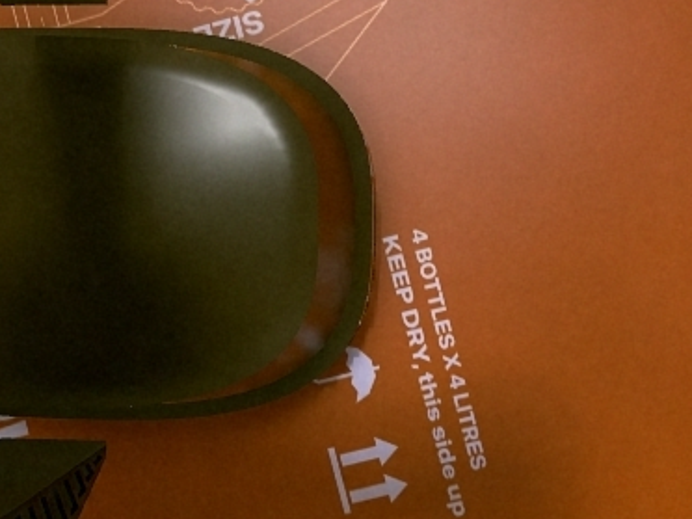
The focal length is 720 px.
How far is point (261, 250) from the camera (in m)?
0.188
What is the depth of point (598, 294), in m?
0.241
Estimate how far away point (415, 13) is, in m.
0.242
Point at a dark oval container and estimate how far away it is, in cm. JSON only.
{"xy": [30, 188], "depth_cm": 19.1}
